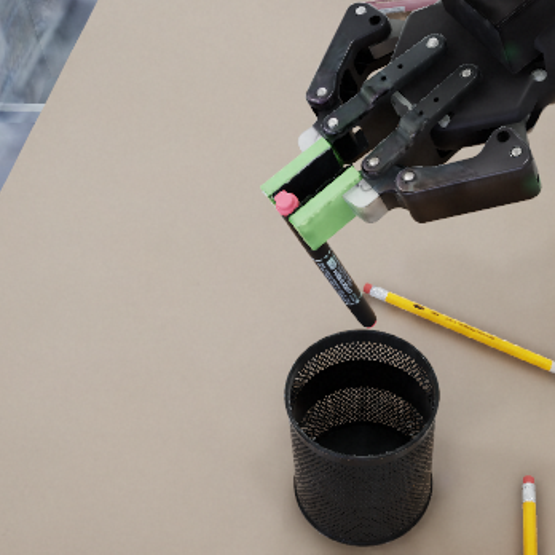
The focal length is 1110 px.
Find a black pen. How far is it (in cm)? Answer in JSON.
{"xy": [346, 286], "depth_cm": 55.9}
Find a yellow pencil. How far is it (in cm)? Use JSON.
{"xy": [517, 350], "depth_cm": 71.9}
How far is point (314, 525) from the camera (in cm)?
64.9
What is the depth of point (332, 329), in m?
0.74
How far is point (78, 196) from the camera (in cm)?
83.0
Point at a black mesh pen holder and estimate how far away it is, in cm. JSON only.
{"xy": [369, 482], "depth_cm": 58.8}
